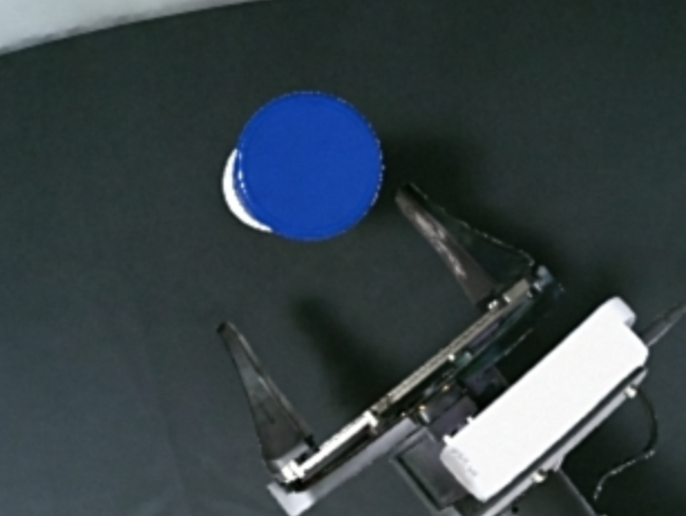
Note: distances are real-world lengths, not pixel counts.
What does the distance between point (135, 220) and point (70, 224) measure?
4.0 centimetres

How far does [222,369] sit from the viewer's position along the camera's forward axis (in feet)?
1.24

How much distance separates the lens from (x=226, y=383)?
1.243 feet

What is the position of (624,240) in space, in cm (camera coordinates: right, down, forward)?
(20.0, -1.3, 42.5)

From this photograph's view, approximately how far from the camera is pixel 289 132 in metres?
0.20

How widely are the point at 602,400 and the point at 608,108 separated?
0.28 m

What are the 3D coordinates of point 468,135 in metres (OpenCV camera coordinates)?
(0.079, -0.078, 0.396)

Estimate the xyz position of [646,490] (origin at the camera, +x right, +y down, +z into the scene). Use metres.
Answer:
(0.244, 0.184, 0.449)

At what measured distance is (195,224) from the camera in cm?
36.8

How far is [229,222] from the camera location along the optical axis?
1.220ft

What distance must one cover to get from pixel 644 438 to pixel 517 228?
0.660 feet

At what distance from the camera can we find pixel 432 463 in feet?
0.84

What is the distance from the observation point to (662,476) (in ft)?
1.48

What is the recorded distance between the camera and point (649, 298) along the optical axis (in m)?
0.43

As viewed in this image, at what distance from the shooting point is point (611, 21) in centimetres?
41.1
